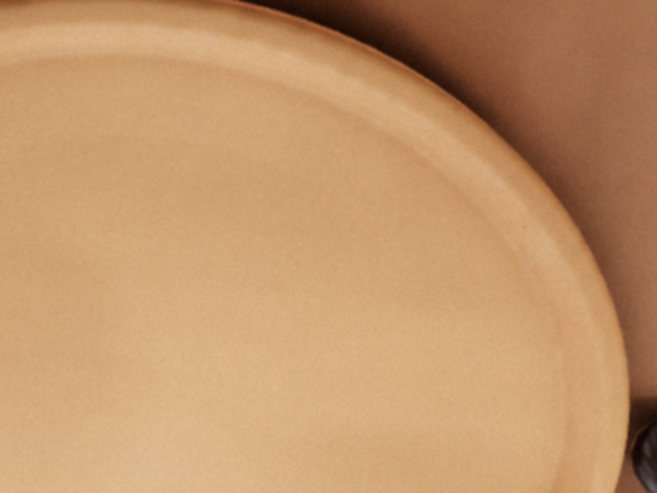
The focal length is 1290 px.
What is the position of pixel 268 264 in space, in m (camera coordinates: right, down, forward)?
(-0.005, 0.001, 0.100)

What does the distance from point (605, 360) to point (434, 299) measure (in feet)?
0.046

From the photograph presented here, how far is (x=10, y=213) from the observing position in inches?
3.86

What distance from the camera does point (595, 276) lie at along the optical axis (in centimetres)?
9.8

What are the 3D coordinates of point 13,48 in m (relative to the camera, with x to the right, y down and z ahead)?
(-0.022, -0.014, 0.089)

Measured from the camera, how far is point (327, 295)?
0.102m

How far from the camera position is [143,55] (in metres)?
0.090

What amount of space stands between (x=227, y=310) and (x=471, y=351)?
0.020 metres

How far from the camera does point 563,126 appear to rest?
102mm

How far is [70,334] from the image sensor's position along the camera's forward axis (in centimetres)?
10.4

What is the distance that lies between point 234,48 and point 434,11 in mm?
17

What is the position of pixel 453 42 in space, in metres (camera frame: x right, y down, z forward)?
(0.009, -0.015, 0.098)

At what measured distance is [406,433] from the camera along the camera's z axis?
11.0 cm

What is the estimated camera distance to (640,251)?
0.108 meters

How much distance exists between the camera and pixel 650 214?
0.106m
